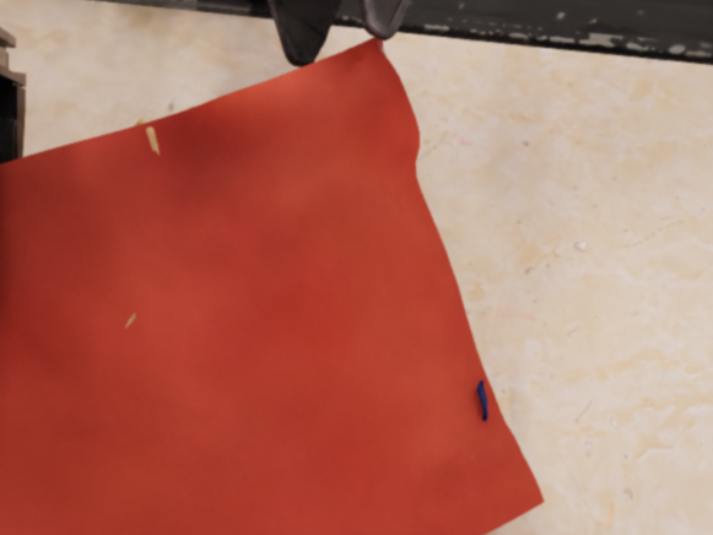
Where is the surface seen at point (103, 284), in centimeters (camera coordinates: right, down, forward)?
(-9.9, 0.7, 34.6)

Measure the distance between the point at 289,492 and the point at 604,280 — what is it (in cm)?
30.3

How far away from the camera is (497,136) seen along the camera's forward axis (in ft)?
2.088

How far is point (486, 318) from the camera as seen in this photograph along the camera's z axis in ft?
1.918

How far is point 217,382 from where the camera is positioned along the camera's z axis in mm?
368

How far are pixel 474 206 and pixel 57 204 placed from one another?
34.6cm

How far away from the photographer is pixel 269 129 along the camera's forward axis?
0.364 m

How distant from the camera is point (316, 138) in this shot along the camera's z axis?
372mm

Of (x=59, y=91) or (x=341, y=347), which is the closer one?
(x=341, y=347)

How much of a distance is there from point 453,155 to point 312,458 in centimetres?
30.9

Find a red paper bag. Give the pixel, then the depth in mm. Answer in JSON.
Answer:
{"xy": [140, 447], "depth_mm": 370}

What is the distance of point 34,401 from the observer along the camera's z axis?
35.3cm

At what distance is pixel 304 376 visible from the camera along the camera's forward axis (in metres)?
0.382

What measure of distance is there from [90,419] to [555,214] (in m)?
0.374

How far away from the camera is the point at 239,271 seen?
0.362 metres

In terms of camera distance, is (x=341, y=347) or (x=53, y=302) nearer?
(x=53, y=302)

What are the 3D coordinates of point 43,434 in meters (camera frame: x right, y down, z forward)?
(-0.128, 0.069, 0.358)

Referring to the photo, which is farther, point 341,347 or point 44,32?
point 44,32
